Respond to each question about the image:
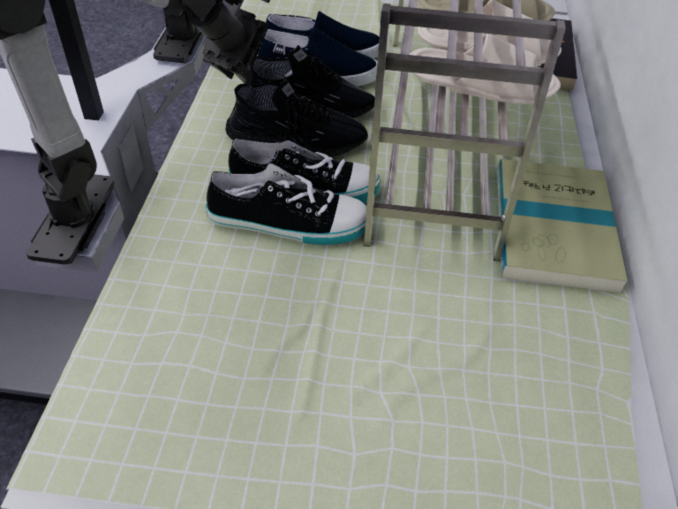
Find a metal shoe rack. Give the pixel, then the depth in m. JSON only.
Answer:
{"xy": [503, 25], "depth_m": 0.808}

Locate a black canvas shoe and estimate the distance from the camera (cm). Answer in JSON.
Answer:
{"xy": [283, 197], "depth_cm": 106.9}

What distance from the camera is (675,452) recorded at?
2.743 ft

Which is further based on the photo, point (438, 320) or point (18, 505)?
point (438, 320)

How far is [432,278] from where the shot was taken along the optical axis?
3.426ft

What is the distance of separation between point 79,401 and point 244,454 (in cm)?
23.6

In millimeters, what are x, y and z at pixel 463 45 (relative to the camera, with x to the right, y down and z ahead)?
(203, -341, 1079)

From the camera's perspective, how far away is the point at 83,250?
1.049 meters

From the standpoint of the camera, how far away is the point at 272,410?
877mm

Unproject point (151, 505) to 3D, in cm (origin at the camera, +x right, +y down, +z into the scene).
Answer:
(-22.3, 29.8, 78.7)

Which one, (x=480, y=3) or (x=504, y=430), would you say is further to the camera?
(x=480, y=3)

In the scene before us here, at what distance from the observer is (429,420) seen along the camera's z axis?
876 millimetres

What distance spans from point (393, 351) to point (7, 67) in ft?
2.125

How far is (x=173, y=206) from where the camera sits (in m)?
1.133

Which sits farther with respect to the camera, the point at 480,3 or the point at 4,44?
the point at 480,3

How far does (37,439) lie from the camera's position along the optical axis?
0.837 meters

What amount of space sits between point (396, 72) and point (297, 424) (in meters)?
0.865

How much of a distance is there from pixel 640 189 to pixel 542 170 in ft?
0.594

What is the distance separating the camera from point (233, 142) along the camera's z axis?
1.123 metres
